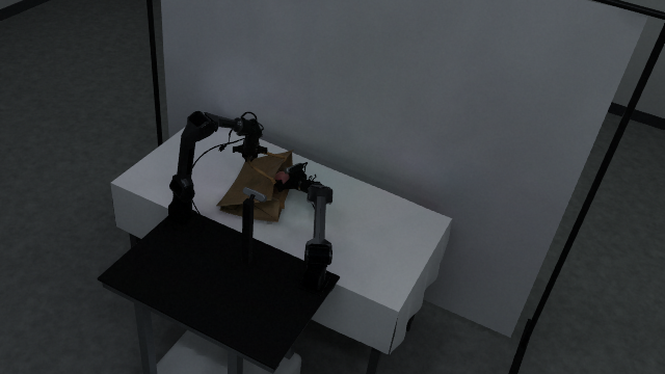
1. Measure the straight-line distance from the point at 274,324 to the point at 177,364. Give it in metres. Round it.
0.7 m
2. Determine whether the point at 177,364 or the point at 648,12 is closer to the camera.
The point at 648,12
3. distance the point at 112,270 and the point at 109,172
Give it in metres. Round it.
1.8 m
